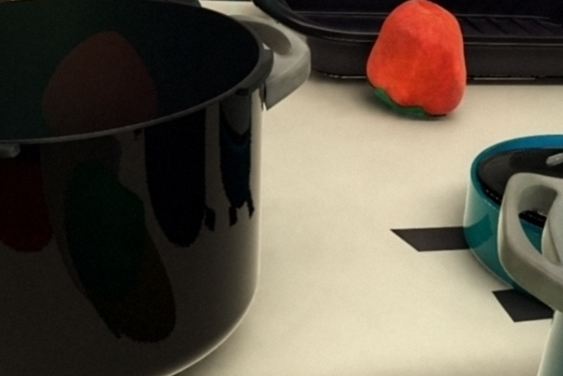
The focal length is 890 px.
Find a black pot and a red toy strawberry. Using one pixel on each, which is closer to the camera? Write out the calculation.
Black pot: pixel (83, 117), depth ≈ 30.0 cm
Red toy strawberry: pixel (420, 82), depth ≈ 43.5 cm
Depths: 30.0 < 43.5
Closer: black pot
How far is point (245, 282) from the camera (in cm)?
25.0
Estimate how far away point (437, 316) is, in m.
0.303
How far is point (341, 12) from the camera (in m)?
0.594
